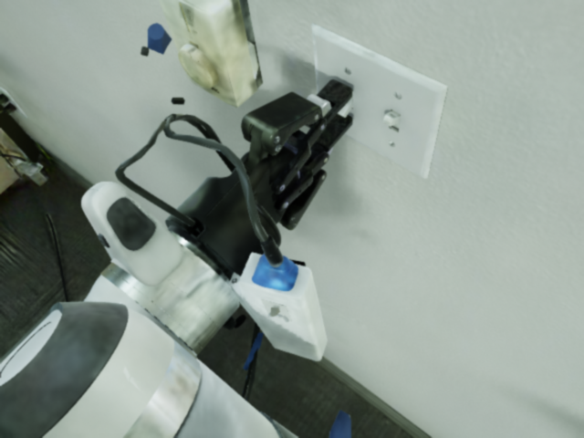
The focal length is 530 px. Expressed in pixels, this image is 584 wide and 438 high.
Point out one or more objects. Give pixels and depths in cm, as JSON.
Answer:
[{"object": "thermostat dial", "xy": [188, 54], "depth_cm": 47.7}, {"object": "light switch plate", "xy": [365, 71], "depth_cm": 40.6}]

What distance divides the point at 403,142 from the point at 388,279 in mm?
306

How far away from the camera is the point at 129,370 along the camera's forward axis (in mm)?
238

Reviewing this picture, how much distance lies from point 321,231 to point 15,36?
0.727 meters

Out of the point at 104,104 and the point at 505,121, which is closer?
the point at 505,121

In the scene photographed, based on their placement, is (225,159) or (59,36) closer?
(225,159)

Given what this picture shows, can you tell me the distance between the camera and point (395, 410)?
1.371 m

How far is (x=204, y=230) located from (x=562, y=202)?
0.829 feet

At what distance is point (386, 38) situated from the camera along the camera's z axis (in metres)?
0.372

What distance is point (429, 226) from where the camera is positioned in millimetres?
529

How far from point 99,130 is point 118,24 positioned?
0.539 metres

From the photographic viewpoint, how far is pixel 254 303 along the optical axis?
1.043 feet

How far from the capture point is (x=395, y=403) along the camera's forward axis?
131.0 centimetres

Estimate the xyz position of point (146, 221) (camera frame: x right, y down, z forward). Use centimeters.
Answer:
(-9.1, 0.1, 33.4)

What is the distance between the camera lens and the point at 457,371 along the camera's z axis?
813 mm

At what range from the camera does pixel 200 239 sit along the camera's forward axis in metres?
0.352

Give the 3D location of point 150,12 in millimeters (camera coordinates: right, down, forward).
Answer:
(-153, -222, 574)

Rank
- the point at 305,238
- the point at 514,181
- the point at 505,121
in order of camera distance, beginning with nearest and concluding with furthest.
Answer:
the point at 505,121, the point at 514,181, the point at 305,238
